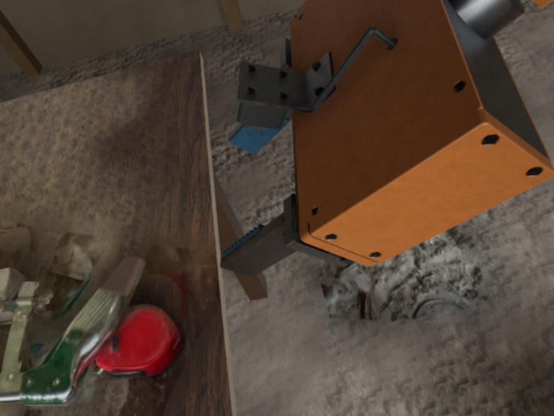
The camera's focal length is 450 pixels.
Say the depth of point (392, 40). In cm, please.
Around 18.2 centimetres
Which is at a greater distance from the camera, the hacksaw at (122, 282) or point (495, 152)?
The hacksaw at (122, 282)
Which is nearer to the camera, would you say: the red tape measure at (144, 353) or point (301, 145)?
Point (301, 145)
